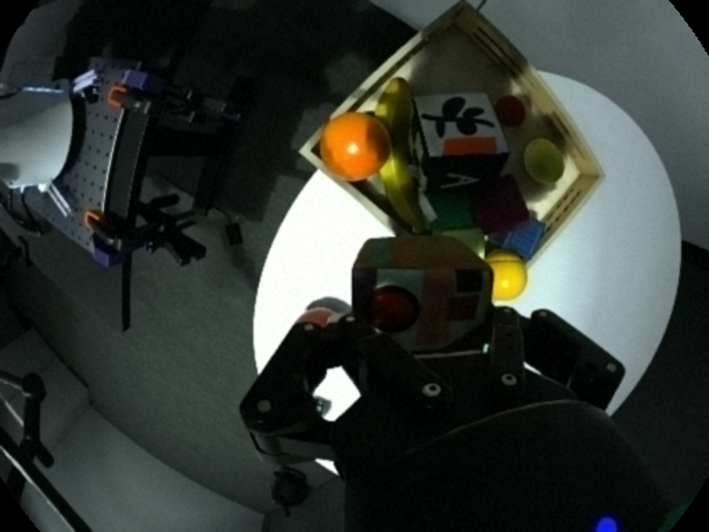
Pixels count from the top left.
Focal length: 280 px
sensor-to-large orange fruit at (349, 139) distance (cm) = 23.7
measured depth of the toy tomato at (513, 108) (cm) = 26.9
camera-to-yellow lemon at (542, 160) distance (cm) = 27.4
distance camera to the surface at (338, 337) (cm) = 12.1
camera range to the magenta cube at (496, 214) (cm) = 26.7
